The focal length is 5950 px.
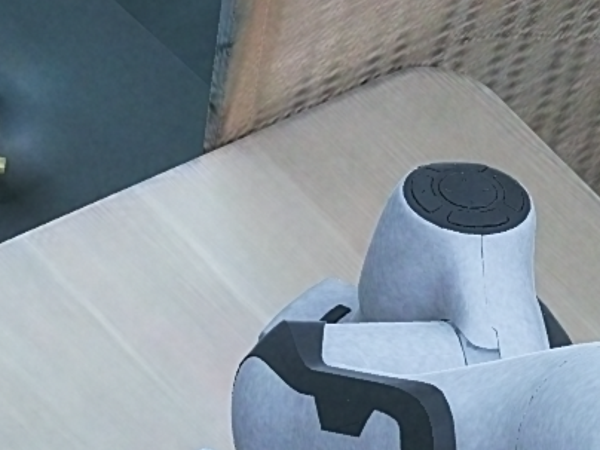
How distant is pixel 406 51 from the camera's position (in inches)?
154.46

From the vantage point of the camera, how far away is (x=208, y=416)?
3657 millimetres

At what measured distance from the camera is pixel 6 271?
3713 millimetres

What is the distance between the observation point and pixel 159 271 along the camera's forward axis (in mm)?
3736

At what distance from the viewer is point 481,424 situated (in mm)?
2932

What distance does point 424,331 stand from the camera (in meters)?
3.136

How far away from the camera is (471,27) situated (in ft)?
12.993

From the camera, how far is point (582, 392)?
2.852 metres
